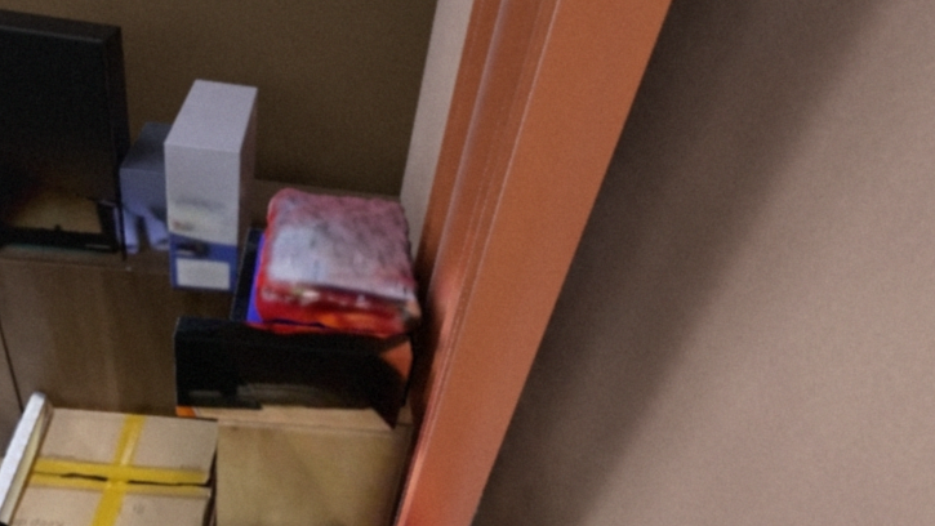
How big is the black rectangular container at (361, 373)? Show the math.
Real size ≈ 31.5 cm
Opposite edges: (174, 365), (406, 382)
Size in pixels = √((406 − 174)² + (382 − 365)²) = 233 px
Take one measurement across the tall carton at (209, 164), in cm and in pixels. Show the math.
Real size ≈ 42.7 cm
Opposite edges: (204, 293), (213, 82)
Size in pixels = √((213 − 204)² + (293 − 82)²) = 211 px
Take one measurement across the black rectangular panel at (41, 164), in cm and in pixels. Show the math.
Real size ≈ 42.9 cm
Opposite edges: (30, 13), (49, 255)
Size in pixels = √((49 − 30)² + (255 − 13)²) = 243 px
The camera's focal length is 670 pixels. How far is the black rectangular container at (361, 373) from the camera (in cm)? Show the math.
Distance from the camera = focal length × real size / size in pixels = 670 × 31.5 / 233 = 90.6 cm
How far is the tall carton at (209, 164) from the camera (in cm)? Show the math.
Distance from the camera = focal length × real size / size in pixels = 670 × 42.7 / 211 = 135.6 cm
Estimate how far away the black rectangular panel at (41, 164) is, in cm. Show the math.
Distance from the camera = focal length × real size / size in pixels = 670 × 42.9 / 243 = 118.3 cm
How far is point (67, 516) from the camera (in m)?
1.298
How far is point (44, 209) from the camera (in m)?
1.253
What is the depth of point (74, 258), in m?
1.324
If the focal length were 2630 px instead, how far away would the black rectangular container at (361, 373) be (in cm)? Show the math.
Distance from the camera = focal length × real size / size in pixels = 2630 × 31.5 / 233 = 355.6 cm
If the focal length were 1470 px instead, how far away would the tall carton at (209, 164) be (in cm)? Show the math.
Distance from the camera = focal length × real size / size in pixels = 1470 × 42.7 / 211 = 297.5 cm
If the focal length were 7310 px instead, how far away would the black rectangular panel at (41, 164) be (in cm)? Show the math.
Distance from the camera = focal length × real size / size in pixels = 7310 × 42.9 / 243 = 1290.5 cm
